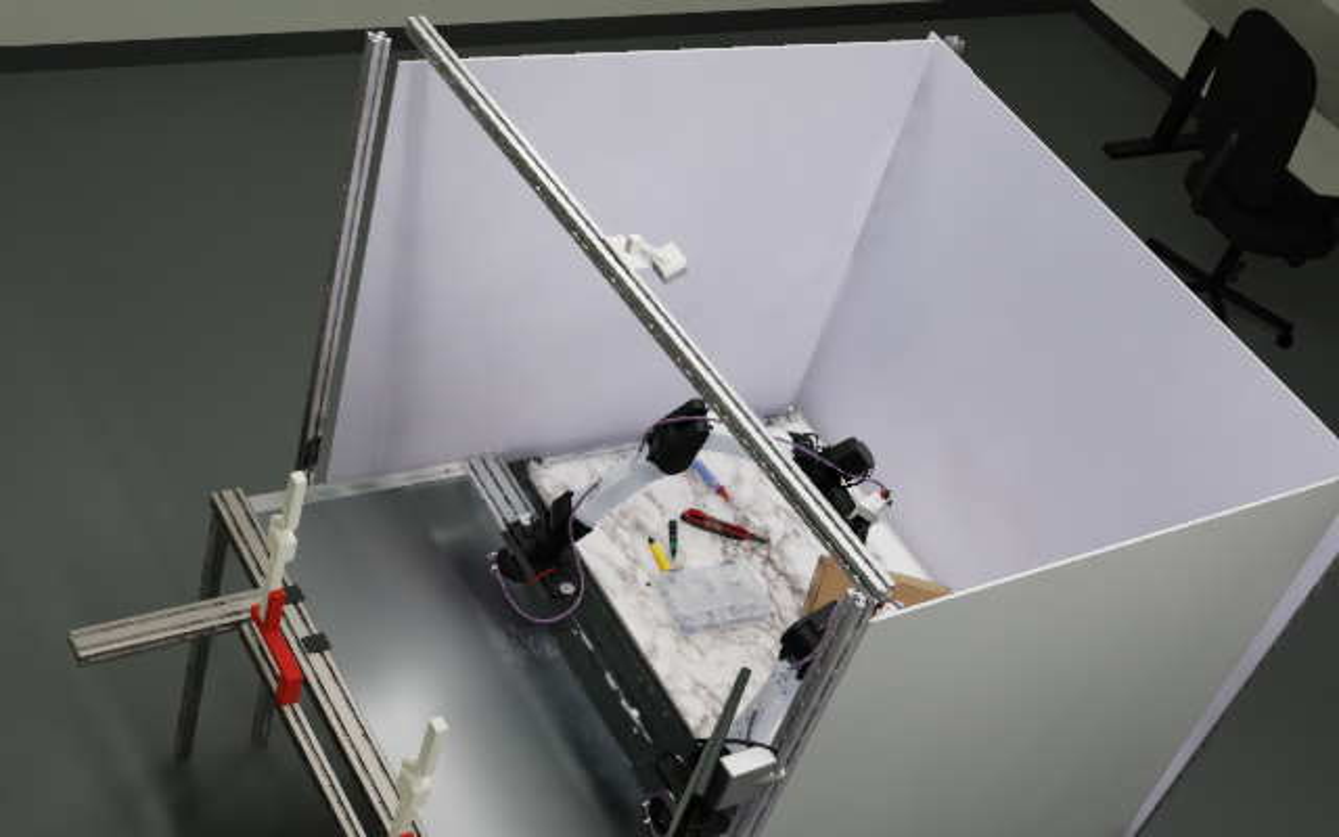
The length of the clear plastic compartment box at (739, 605) is about 0.21 metres.
The estimated depth of the clear plastic compartment box at (739, 605) from the camera is 3.52 metres.
